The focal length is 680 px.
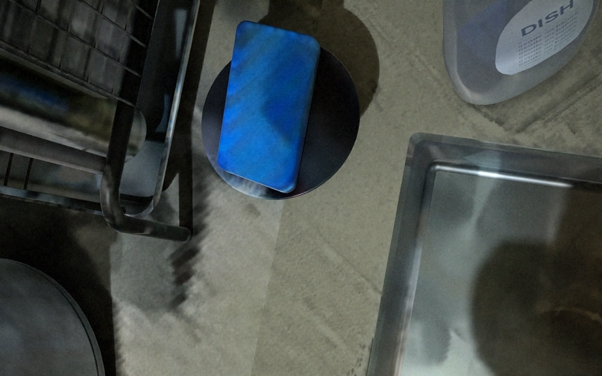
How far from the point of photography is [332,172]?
20.94 inches

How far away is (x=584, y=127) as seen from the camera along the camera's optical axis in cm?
54.9

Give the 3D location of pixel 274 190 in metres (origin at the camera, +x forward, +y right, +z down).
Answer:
(0.542, -0.021, 0.002)

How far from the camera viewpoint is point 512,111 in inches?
22.32

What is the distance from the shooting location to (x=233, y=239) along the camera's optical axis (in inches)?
24.54

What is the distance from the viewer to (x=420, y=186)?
706 millimetres

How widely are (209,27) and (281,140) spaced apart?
19.2cm

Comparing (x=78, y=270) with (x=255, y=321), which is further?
(x=78, y=270)

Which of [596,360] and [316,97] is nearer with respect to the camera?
[316,97]

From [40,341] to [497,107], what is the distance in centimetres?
42.5

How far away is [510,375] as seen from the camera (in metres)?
0.684

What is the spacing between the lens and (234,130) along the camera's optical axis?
0.539 metres

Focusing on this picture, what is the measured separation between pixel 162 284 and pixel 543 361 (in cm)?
38.2

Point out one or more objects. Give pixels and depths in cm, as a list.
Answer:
- blue sponge (250, 133): 53.5 cm

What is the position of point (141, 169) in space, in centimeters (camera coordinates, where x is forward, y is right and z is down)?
(62.8, -14.7, -1.7)

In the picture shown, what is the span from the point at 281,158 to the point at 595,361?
384 millimetres

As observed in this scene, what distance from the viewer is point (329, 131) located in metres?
0.538

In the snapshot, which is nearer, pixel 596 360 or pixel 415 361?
pixel 596 360
